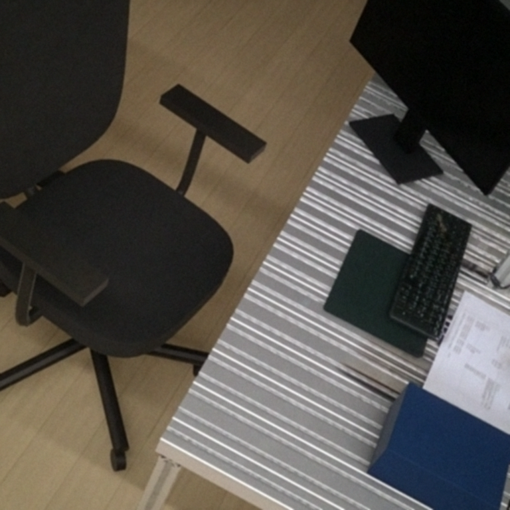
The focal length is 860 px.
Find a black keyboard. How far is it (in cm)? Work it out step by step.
Position in the image: (426, 273)
Opposite edges: (407, 263), (456, 280)
Span in pixels = √((456 - 407)² + (280 - 263)²) = 52 px
Actual span ≈ 11.0 cm
Depth = focal length × actual span / span in pixels = 860 × 11.0 / 52 = 181.9 cm
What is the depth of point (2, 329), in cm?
227.9
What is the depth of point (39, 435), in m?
2.11
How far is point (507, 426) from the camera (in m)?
1.57
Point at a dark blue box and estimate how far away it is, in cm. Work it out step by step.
Position in the image: (466, 474)
Opposite edges: (383, 425), (504, 489)
Span in pixels = √((504 - 383)² + (489 - 425)²) = 137 px
Actual span ≈ 21.6 cm
Depth = focal length × actual span / span in pixels = 860 × 21.6 / 137 = 135.6 cm
